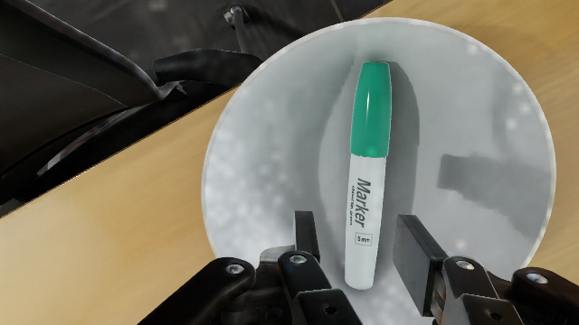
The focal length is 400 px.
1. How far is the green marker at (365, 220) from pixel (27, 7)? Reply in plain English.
Measured point to point, the green marker at (365, 220) and pixel (27, 7) are 203 mm apart.
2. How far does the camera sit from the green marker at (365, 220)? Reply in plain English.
The depth of the green marker at (365, 220) is 239 mm.
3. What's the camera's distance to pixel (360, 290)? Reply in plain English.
The camera sees pixel (360, 290) at a depth of 258 mm.
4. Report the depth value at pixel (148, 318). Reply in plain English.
The distance between the lens and pixel (148, 318) is 91 mm.
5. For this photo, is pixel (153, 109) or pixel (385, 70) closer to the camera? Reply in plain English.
Looking at pixel (153, 109) and pixel (385, 70), the camera sits closer to pixel (385, 70).
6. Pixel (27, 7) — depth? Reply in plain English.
Pixel (27, 7) appears at a camera distance of 184 mm.
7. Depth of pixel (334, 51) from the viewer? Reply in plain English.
Pixel (334, 51) appears at a camera distance of 219 mm.
